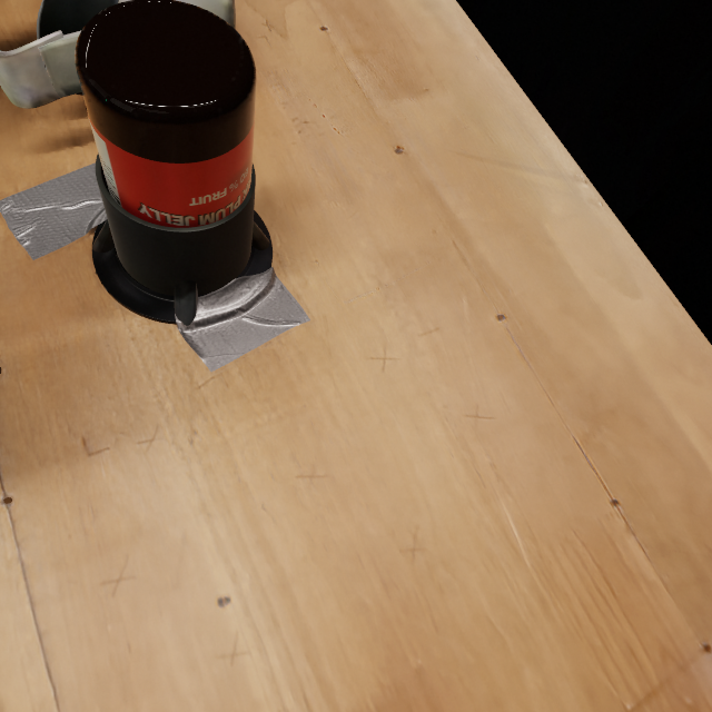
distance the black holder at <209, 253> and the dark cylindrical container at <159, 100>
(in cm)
8.9
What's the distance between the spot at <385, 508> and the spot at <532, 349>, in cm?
15.0
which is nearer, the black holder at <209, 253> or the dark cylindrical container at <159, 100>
dark cylindrical container
